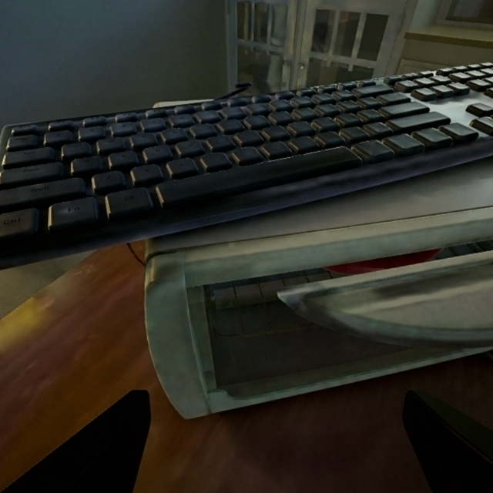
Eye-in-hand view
Compute the x-y correction (gripper frame, no approach) needed to point the gripper at the black keyboard at column 364, row 141. In centimetres, please. Use signs: + is right and up.

7, 8

Compute the x-y correction (gripper frame, no approach) needed to point the gripper at the spot at column 469, row 290. In centimetres, please. Use signs: + is right and up.

10, 1

Compute the x-y correction (gripper frame, no approach) needed to point the gripper at the spot at column 185, row 294. In centimetres, please. Positive means right and up.

-3, 1

Is the black keyboard at column 364, row 141 still farther away than 30cm along the line the tool tip is pointing? (Y/N)

N.

In the left-right direction, how far is the spot at column 154, row 387 from the fingers in centimetres? Positive means right.

-10

How far away from the viewer does the spot at column 185, row 294 sit in centimetres?

13

